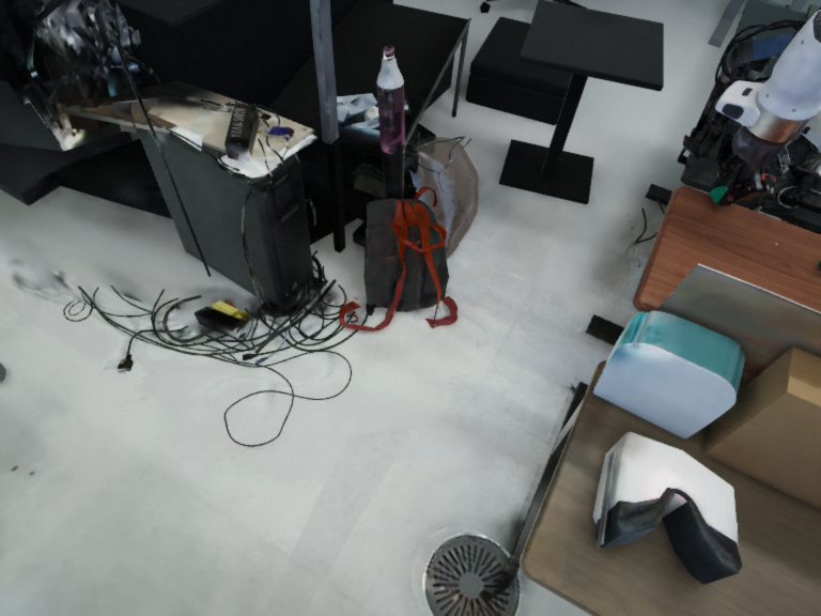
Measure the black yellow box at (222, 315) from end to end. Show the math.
Real size ≈ 15.1 cm
Endpoints: (203, 308), (250, 327)
Size in pixels = √((250 − 203)² + (327 − 308)²) = 51 px
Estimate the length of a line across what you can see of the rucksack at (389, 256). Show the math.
Real size ≈ 36.3 cm
Endpoints: (381, 198), (398, 312)
Size in pixels = √((398 − 381)² + (312 − 198)²) = 115 px
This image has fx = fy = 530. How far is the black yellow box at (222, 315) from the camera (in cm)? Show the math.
Depth = focal length × real size / size in pixels = 530 × 15.1 / 51 = 156.9 cm
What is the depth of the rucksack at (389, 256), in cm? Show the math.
Depth = focal length × real size / size in pixels = 530 × 36.3 / 115 = 167.3 cm
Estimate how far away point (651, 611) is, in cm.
72.8
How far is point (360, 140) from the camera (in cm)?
159.4
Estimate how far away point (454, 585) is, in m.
1.280
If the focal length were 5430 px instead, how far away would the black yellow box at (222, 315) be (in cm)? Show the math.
Depth = focal length × real size / size in pixels = 5430 × 15.1 / 51 = 1607.7 cm
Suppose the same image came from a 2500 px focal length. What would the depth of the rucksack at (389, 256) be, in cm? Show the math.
Depth = focal length × real size / size in pixels = 2500 × 36.3 / 115 = 789.1 cm
